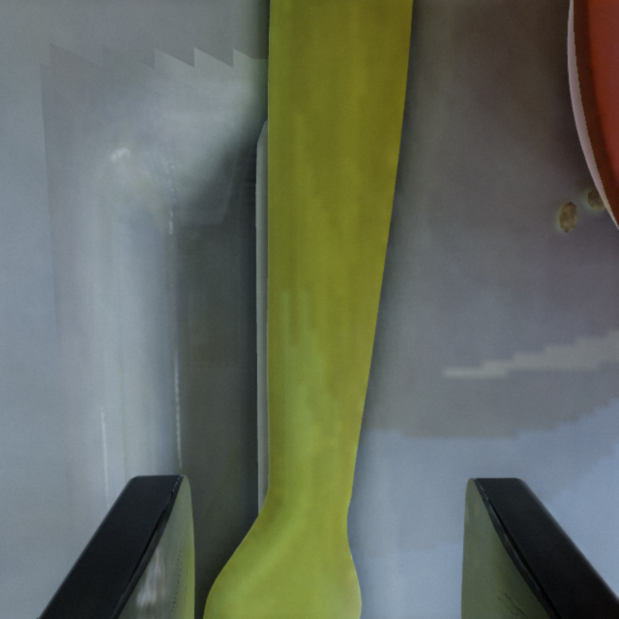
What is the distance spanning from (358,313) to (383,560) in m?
0.048

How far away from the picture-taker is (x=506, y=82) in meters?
0.116

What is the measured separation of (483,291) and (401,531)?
0.151ft

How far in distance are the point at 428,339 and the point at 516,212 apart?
27mm

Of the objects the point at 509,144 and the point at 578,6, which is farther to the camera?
the point at 509,144

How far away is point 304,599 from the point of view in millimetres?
121

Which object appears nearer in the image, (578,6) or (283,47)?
(578,6)

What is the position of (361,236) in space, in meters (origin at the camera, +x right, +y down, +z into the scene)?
(0.008, -0.012, 0.111)

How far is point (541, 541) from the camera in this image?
6.7cm

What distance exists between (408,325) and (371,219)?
0.82 inches

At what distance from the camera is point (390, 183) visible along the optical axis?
111mm

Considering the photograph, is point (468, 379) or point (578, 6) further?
point (468, 379)

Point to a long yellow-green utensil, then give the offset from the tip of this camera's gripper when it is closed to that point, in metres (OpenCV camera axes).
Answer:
(319,307), offset (-0.001, -0.030, 0.025)

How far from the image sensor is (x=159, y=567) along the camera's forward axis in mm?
66

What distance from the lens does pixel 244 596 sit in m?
0.120

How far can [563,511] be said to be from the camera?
0.131 meters

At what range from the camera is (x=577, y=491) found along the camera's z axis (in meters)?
0.130

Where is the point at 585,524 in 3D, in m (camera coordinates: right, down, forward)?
(0.052, 0.041, 0.132)
